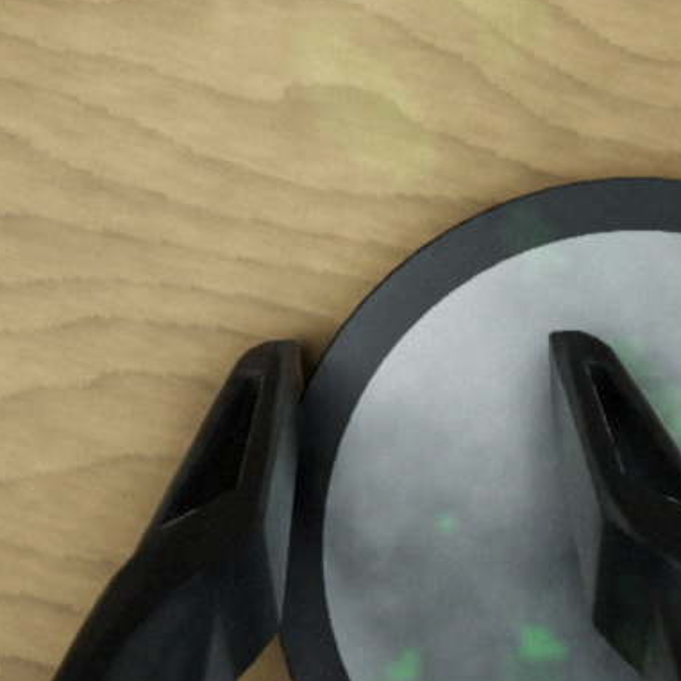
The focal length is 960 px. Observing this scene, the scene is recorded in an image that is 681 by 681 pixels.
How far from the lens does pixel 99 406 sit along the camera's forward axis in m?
0.10

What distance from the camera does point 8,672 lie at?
4.02 inches

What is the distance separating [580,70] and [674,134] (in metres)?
0.01

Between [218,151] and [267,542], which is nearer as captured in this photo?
[267,542]

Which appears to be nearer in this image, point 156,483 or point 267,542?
point 267,542

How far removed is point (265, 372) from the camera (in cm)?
9.0

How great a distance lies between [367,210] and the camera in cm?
9.8

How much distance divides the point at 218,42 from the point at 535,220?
38mm

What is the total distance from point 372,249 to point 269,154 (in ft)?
0.05

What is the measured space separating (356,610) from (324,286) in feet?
0.10

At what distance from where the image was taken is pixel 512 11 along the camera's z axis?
0.10 m

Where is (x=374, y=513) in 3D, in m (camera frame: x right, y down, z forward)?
(0.003, 0.017, 0.094)

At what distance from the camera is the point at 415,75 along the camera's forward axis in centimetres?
9.7

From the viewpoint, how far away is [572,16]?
0.316ft

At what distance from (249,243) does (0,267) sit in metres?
0.03

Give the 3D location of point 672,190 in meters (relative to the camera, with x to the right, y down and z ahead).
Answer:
(0.032, -0.015, 0.091)

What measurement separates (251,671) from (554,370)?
0.04 metres

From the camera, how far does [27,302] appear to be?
101 mm

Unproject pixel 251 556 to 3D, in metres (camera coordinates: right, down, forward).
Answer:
(-0.007, 0.016, 0.073)

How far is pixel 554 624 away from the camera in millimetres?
93

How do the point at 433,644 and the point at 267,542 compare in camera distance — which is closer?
the point at 267,542
